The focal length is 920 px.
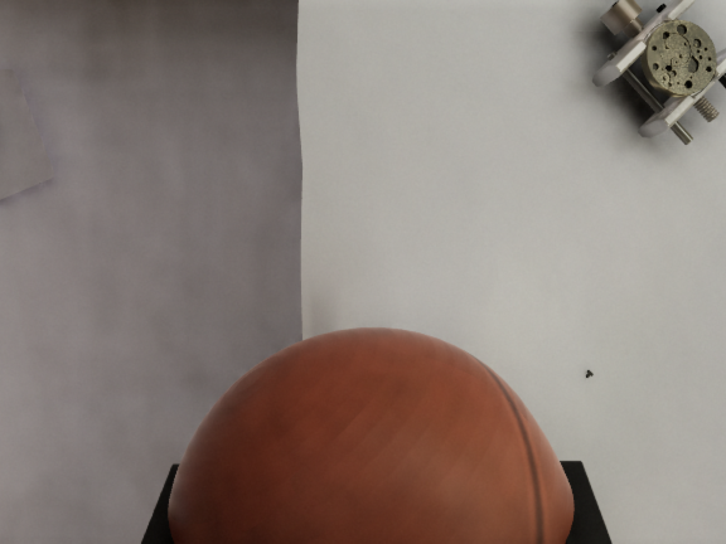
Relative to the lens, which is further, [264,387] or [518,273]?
[518,273]

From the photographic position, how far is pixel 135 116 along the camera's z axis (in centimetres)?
37.3

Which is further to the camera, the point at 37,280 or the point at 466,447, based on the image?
the point at 37,280

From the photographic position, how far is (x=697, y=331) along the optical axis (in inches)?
8.33

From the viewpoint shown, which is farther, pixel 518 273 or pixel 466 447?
pixel 518 273

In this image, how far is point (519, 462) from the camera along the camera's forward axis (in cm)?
12.5

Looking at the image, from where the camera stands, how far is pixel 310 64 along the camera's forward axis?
20.1 cm

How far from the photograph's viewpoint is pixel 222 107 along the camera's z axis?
0.379 metres

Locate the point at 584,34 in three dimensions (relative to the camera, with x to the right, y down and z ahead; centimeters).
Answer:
(5.1, -5.5, 21.1)

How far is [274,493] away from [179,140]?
0.913 feet

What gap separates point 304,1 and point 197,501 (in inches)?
4.70

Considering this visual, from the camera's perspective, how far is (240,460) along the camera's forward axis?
4.80 inches

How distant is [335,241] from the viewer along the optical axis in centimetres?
20.0

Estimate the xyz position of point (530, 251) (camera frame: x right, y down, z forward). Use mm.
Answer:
(38, -5, 207)

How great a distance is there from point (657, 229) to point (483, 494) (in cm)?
11.4

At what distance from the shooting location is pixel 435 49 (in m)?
0.206

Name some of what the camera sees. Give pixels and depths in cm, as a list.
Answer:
- watch movement holder (682,76): 20.0 cm

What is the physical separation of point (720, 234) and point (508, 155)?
0.054m
